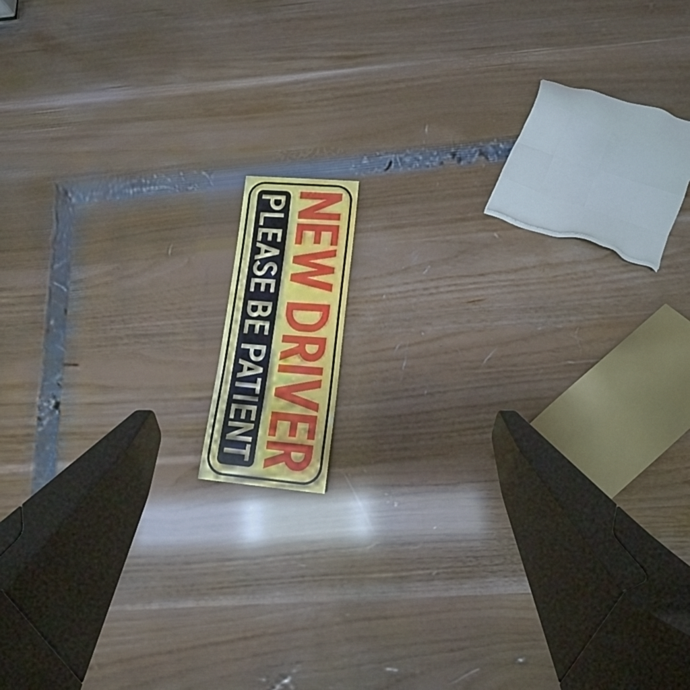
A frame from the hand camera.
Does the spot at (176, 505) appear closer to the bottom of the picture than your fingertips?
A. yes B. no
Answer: A
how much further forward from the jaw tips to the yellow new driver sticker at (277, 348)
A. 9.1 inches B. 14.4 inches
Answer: A
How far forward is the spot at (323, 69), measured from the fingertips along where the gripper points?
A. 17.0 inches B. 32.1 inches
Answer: A
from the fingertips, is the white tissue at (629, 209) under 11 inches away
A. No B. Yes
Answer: A
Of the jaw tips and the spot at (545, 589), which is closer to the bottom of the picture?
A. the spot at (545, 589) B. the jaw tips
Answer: A
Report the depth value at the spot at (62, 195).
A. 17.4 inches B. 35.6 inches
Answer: A
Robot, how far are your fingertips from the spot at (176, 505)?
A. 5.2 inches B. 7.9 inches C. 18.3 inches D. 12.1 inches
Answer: D
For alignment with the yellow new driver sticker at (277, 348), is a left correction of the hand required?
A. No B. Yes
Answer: B
